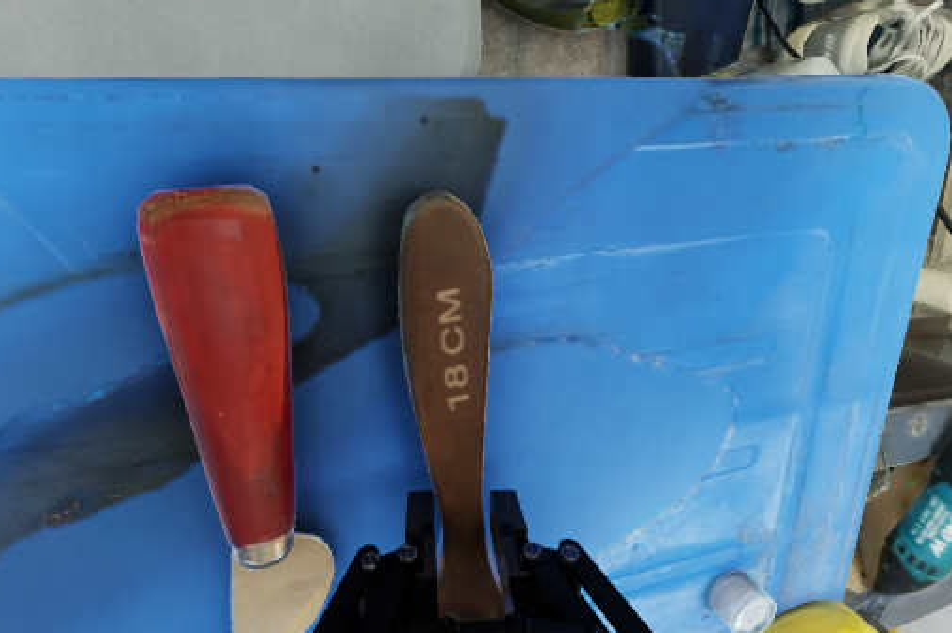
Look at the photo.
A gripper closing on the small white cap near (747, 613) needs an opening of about 0.028 meters.
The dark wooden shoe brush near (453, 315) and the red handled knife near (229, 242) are 0.059 meters apart.
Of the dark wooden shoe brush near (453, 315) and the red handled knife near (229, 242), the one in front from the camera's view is the red handled knife.
